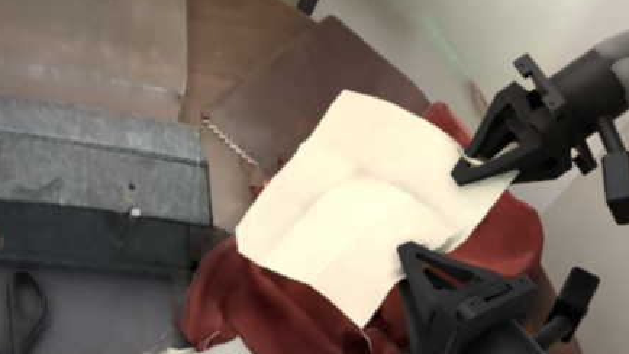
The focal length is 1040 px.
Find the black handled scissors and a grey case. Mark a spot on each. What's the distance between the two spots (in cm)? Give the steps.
Black handled scissors: pixel (19, 335), depth ≈ 80.2 cm
Grey case: pixel (71, 193), depth ≈ 83.8 cm
Gap in the image plane ≈ 11.4 cm
Depth gap = 83.8 - 80.2 = 3.6 cm
Straight-line distance = sqrt(gap in the image plane^2 + depth gap^2) = sqrt(11.4^2 + 3.6^2) = 12.0 cm
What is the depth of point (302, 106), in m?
1.08
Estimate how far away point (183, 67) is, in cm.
102.4
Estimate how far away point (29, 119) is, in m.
0.87
